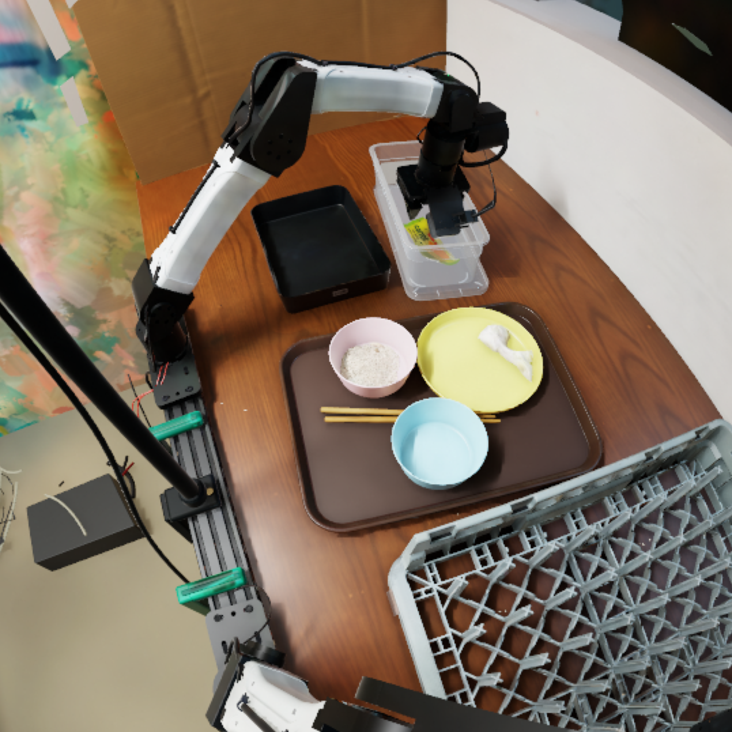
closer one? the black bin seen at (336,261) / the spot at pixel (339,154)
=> The black bin seen at (336,261)
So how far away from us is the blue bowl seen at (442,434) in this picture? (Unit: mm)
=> 666 millimeters
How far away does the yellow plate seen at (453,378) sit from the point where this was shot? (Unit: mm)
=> 717 millimeters
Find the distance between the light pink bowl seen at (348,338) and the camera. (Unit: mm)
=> 734 millimeters
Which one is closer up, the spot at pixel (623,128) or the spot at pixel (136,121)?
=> The spot at pixel (623,128)
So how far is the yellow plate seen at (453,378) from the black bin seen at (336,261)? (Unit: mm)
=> 303 millimeters
